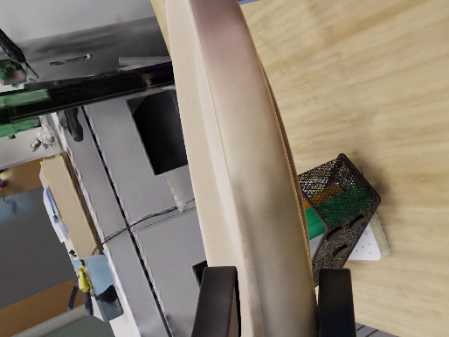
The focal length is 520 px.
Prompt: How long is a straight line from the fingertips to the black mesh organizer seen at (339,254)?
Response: 38.1 cm

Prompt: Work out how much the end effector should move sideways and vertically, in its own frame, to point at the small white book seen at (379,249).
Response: 8.1 cm to the right, 23.1 cm down

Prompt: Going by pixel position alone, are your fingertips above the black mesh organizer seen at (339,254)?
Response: no

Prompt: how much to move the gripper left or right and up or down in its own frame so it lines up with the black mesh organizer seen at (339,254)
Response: 4.5 cm to the right, 24.3 cm down

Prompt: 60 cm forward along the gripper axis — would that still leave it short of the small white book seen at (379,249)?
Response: no

